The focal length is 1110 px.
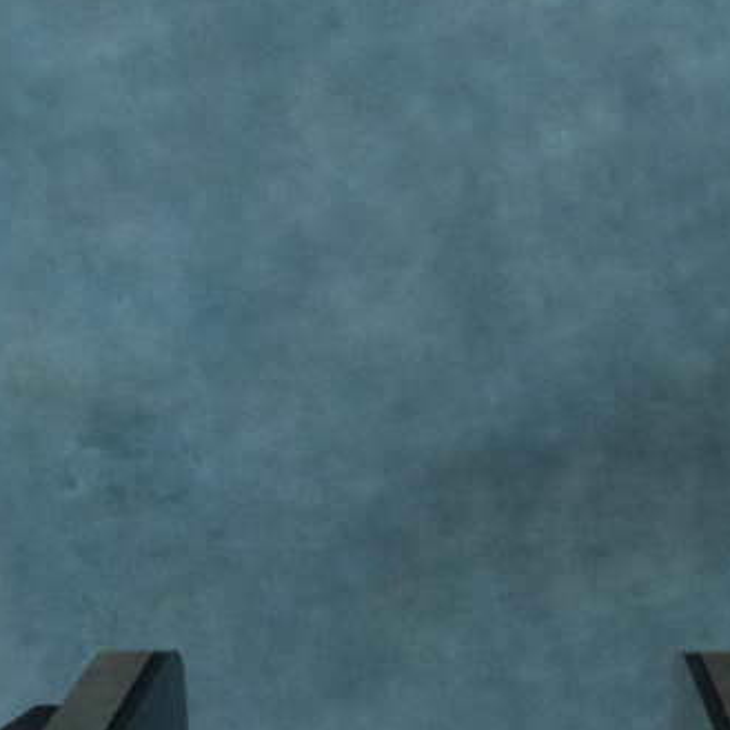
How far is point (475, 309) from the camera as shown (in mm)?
205

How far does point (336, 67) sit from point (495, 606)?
4.16 inches

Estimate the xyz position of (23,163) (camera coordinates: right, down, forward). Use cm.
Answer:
(-6.2, -3.7, 20.9)

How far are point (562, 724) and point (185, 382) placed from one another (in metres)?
0.10

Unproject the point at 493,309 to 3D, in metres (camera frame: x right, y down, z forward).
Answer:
(0.024, -0.010, 0.204)

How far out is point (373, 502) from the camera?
21.3 cm

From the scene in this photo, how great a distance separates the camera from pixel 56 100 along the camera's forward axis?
0.677 feet

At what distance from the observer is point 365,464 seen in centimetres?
21.2

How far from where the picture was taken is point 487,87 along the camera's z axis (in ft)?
0.65

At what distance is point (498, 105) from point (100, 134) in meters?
0.07

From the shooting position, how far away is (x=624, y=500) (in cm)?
20.8

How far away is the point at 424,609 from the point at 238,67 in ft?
0.35

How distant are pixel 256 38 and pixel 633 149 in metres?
0.07

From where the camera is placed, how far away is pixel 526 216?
0.20 metres

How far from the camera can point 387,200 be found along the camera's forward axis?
20.3 centimetres

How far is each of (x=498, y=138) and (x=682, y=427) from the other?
0.06m

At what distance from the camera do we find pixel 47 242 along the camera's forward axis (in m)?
0.21

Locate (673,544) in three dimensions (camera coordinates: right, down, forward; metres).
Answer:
(0.059, 0.034, 0.208)
